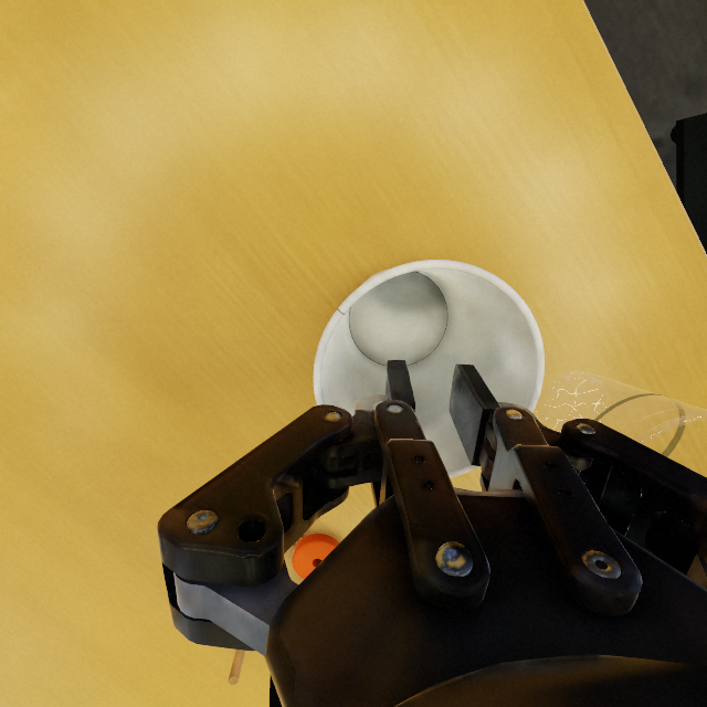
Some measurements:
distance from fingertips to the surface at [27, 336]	25 centimeters.
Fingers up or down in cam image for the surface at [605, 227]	Up.
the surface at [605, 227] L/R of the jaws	Right.
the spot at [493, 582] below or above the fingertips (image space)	Below.
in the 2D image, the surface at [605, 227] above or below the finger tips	Above.
